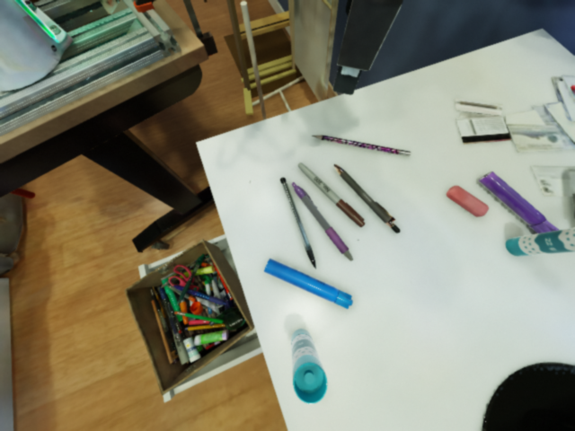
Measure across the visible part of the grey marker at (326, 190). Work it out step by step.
Physical span ~ 13.6 cm
Opposite edges: (298, 164), (364, 225)
Apparent span = sqrt((364 - 298)**2 + (225 - 164)**2) = 90 px
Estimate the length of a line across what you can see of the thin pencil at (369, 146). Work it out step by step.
Physical span ~ 16.2 cm
Opposite edges: (312, 135), (410, 154)
Apparent span = sqrt((410 - 312)**2 + (154 - 135)**2) = 100 px
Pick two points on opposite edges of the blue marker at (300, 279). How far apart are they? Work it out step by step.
Physical span ~ 11.7 cm
Opposite edges: (266, 264), (352, 303)
Apparent span = sqrt((352 - 266)**2 + (303 - 264)**2) = 94 px
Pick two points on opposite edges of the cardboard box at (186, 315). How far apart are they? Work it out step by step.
Physical span ~ 24.4 cm
Opposite edges: (156, 268), (214, 359)
Apparent span = sqrt((214 - 156)**2 + (359 - 268)**2) = 108 px
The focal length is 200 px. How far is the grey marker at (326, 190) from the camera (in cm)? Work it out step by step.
Depth = focal length * physical span / apparent span = 200 * 13.6 / 90 = 30.2 cm
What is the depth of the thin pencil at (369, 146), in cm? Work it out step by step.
Depth = focal length * physical span / apparent span = 200 * 16.2 / 100 = 32.4 cm
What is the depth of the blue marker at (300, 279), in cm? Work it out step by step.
Depth = focal length * physical span / apparent span = 200 * 11.7 / 94 = 24.9 cm
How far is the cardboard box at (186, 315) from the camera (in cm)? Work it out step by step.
Depth = focal length * physical span / apparent span = 200 * 24.4 / 108 = 45.2 cm
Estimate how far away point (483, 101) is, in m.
0.360
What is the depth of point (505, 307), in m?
0.259
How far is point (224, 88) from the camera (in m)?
1.327
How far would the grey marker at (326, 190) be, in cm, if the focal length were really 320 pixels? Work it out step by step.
Depth = focal length * physical span / apparent span = 320 * 13.6 / 90 = 48.4 cm
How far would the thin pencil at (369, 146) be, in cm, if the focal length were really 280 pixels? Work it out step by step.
Depth = focal length * physical span / apparent span = 280 * 16.2 / 100 = 45.4 cm
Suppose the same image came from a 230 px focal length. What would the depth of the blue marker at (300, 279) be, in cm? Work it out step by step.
Depth = focal length * physical span / apparent span = 230 * 11.7 / 94 = 28.6 cm
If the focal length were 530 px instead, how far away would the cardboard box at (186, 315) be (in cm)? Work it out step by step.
Depth = focal length * physical span / apparent span = 530 * 24.4 / 108 = 119.7 cm
